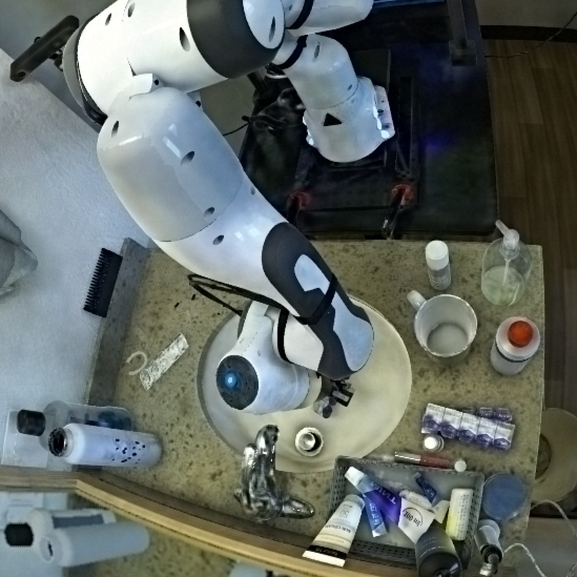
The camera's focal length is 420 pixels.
Prompt: what's the gap in depth from the point at <281, 352> to the white mug at <454, 337>
Reply in plain English.
Response: Looks like 103mm.

Prompt: how far the sun cream tube at <333, 547> from the tall white bottle at <101, 442>
Reply in plain English.
Response: About 425mm apart.

Prompt: How far is the point at <108, 149> from me, looking through this camera? Reply in plain English.
Response: Roughly 290mm.

Prompt: How far off is the white mug at <454, 337> from the point at <548, 507>? Reply in plain English.
Response: 1005mm

